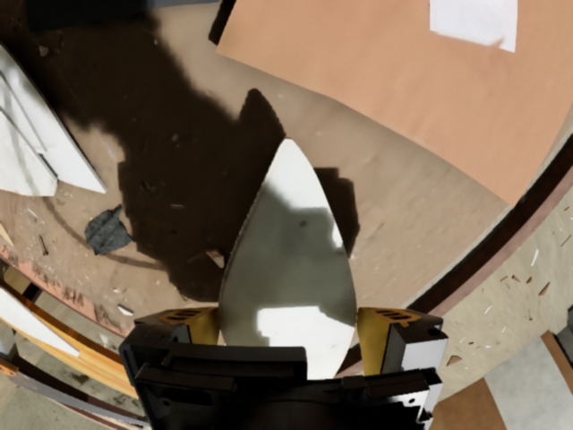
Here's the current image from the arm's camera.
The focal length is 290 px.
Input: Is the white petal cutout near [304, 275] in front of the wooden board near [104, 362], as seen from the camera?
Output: Yep
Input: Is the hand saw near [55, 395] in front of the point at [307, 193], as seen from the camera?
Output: Nope
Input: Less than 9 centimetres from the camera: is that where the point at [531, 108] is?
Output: Nope
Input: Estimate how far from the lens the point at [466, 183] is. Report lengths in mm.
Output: About 172 millimetres.
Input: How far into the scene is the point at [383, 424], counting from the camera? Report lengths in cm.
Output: That's 8.1 centimetres.
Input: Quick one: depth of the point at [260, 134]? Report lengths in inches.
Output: Looks like 6.0 inches.
